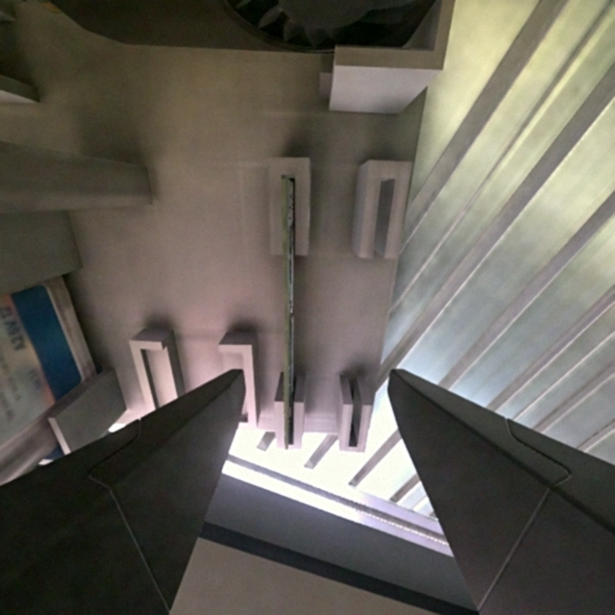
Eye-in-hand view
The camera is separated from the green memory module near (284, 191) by 9 centimeters.
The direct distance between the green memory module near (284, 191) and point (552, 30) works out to 12 centimeters.
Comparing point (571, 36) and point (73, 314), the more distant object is point (73, 314).
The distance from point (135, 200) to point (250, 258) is 5 centimeters.
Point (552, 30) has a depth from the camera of 10 centimeters.
